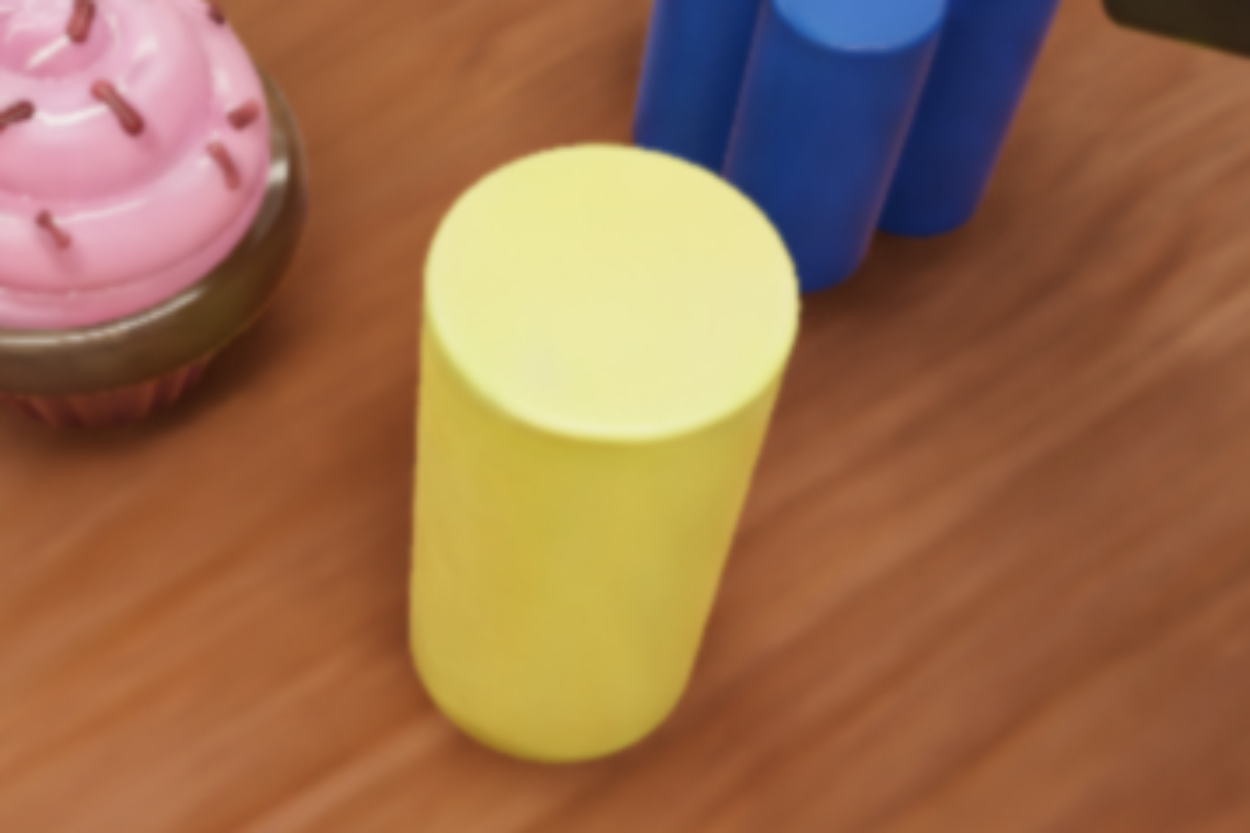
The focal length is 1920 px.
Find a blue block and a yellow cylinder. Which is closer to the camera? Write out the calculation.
Blue block: at (852, 92), depth ≈ 19.9 cm
Yellow cylinder: at (632, 358), depth ≈ 14.8 cm
Compare the depths: 14.8 < 19.9
Answer: yellow cylinder
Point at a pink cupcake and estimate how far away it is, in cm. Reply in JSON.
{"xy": [50, 124], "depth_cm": 17.8}
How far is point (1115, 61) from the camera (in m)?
0.249
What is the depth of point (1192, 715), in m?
0.197
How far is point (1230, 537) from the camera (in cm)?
20.9
